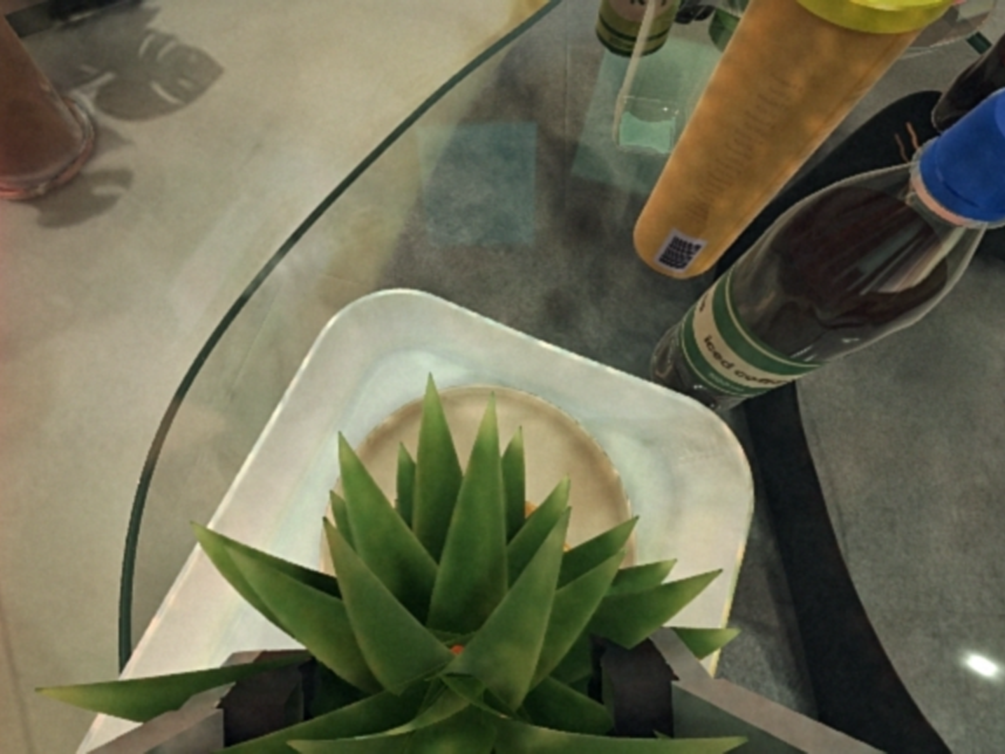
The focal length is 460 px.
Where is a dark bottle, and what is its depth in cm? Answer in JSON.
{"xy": [875, 226], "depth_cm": 15.1}
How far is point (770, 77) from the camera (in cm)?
20.4
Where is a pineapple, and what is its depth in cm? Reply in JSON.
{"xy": [498, 648], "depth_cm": 5.1}
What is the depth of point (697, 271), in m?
0.347
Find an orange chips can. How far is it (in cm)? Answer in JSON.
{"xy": [717, 191], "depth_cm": 26.6}
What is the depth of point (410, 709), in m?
0.076
